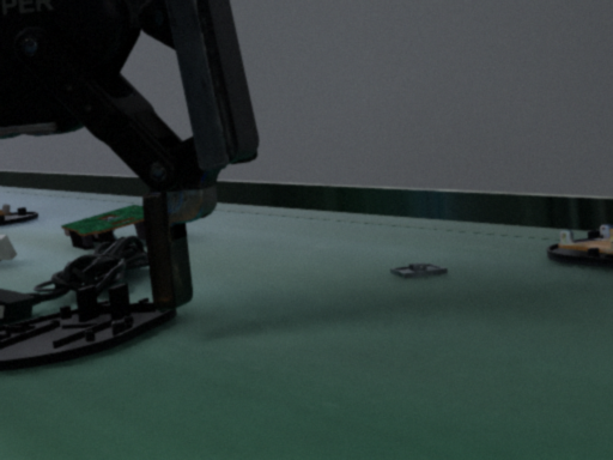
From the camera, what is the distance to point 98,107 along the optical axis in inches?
21.58

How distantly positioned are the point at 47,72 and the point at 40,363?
9.2 cm

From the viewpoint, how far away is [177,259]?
563mm

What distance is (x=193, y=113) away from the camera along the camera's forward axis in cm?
54.1

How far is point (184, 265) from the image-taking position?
570 millimetres

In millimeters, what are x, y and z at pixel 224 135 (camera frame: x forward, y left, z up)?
(543, 25, 29)

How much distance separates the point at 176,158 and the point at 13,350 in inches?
3.18

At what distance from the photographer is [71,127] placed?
56.3 cm

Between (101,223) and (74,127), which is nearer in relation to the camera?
(74,127)

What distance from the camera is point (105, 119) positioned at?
54.8cm

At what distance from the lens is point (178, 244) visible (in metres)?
0.565

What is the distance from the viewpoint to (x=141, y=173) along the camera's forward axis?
1.809ft

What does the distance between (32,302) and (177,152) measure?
13.2 centimetres

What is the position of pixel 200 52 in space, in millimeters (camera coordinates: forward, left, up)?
(539, 33, 55)

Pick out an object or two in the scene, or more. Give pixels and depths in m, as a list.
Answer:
- black cable (121, 248): 0.761 m
- small grey square plate (430, 267): 0.683 m
- green circuit board (90, 228): 0.918 m

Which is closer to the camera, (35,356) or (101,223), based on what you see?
(35,356)

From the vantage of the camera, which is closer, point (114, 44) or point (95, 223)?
point (114, 44)

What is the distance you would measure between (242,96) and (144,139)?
1.36 inches
